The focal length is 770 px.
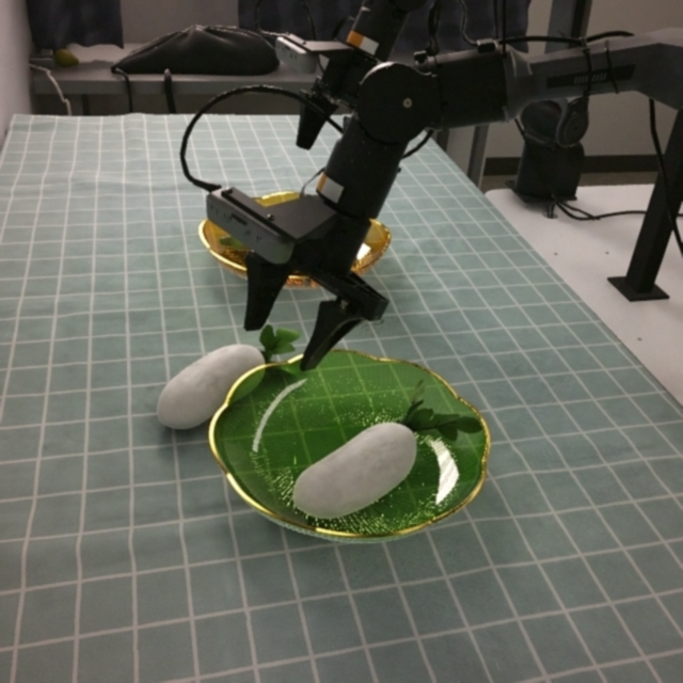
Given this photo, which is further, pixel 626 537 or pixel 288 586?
pixel 626 537

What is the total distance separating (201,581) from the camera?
589 mm

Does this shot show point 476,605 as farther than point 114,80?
No

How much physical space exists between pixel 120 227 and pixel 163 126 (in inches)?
16.71

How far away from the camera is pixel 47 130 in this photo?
4.469ft

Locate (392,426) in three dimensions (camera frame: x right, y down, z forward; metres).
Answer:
(0.044, 0.074, 0.671)

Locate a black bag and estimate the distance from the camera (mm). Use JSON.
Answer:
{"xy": [202, 46], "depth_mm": 1769}

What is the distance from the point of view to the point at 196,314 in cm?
89.9

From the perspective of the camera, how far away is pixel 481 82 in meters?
0.578

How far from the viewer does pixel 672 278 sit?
3.493ft

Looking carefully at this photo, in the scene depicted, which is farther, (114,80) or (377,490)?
(114,80)

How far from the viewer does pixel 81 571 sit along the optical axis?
58.8cm

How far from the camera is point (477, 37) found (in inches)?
80.37

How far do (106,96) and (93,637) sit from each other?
5.974 ft

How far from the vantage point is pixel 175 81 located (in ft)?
5.757

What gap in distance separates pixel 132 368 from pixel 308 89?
3.991ft

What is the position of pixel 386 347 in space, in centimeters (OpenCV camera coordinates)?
(5.1, 0.7, 87.1)

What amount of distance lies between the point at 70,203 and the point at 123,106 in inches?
42.79

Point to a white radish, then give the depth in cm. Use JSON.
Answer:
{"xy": [177, 403], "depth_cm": 70.6}
